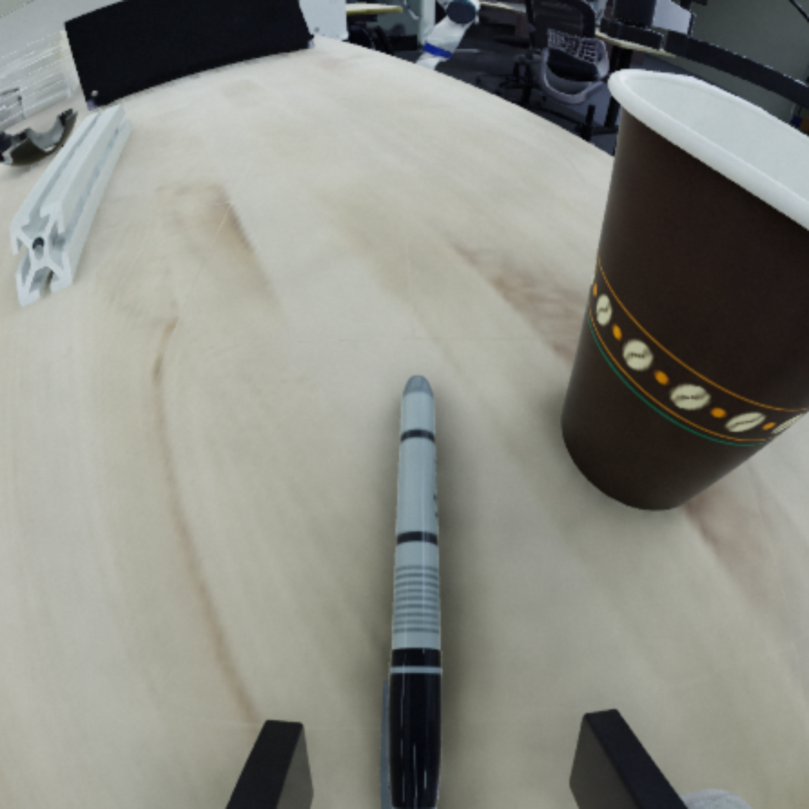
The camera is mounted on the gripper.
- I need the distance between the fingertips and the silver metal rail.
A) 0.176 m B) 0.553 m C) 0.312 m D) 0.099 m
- C
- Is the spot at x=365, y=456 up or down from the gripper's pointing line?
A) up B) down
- A
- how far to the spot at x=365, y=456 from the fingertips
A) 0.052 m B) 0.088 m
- B
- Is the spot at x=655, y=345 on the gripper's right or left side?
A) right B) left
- A
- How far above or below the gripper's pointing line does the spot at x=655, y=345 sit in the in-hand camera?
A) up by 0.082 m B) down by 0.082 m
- A
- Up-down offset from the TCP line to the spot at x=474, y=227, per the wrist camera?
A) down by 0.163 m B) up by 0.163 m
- B
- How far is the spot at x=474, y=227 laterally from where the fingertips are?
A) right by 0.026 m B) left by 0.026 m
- A
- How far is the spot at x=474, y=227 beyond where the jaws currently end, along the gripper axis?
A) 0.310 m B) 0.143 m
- B
